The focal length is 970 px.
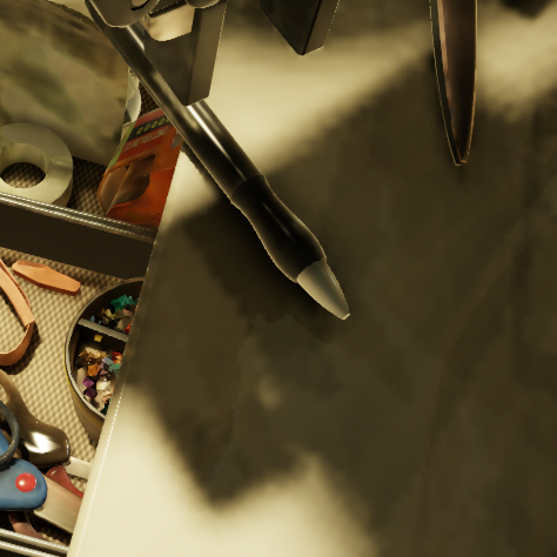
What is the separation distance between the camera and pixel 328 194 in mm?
301

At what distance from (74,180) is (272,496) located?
307 millimetres

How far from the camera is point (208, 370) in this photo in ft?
0.874

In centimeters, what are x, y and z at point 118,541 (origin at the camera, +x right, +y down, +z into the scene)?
(-4.0, 6.6, 24.0)

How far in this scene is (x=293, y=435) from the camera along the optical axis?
262 millimetres

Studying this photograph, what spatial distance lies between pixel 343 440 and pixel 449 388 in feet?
0.115

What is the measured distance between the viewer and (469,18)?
336 mm

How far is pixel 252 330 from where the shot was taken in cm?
27.5

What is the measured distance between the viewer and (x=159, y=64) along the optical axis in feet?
0.809

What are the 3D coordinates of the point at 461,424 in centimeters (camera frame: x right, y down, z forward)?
(5.0, 4.0, 27.3)

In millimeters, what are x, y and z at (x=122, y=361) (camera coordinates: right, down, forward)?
(-43, 23, 264)

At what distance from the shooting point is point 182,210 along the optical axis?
28.8cm

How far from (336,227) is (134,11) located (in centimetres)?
11.7

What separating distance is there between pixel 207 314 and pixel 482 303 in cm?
8.1

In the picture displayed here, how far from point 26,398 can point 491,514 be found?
26.3 centimetres

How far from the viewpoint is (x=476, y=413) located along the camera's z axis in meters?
0.276

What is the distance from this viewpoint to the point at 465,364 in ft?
0.927
